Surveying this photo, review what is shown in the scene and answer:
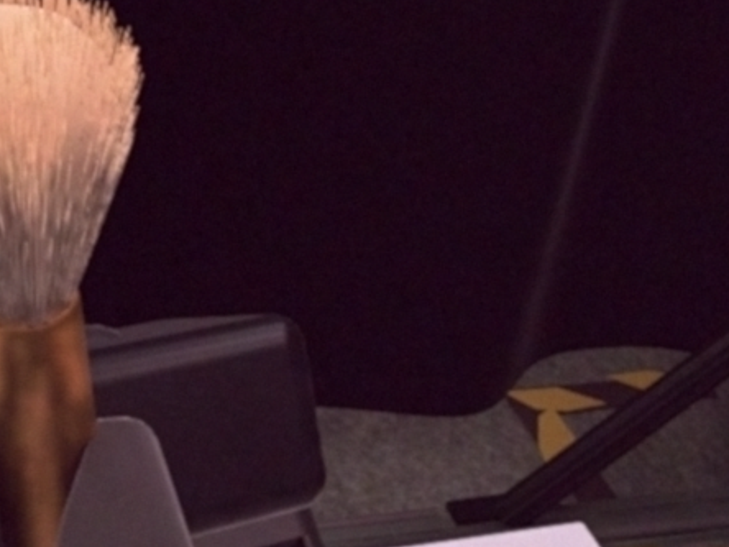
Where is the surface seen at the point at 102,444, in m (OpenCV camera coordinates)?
(-0.015, 0.010, 0.076)

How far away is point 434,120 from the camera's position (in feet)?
4.365

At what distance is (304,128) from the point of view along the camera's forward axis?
4.289ft

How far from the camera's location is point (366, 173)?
1353 millimetres

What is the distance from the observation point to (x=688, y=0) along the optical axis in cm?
142.3

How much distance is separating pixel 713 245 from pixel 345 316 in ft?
1.572

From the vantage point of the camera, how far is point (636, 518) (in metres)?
1.412

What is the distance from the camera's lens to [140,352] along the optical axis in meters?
0.144

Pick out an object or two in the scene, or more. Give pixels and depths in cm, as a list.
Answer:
- makeup brush (0, 156): 6.1 cm

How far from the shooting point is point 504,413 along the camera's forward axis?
1594 millimetres

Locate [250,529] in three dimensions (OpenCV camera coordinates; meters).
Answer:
(-0.019, 0.043, 0.222)

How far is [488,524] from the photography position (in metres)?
1.377

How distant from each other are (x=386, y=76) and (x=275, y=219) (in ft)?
0.630
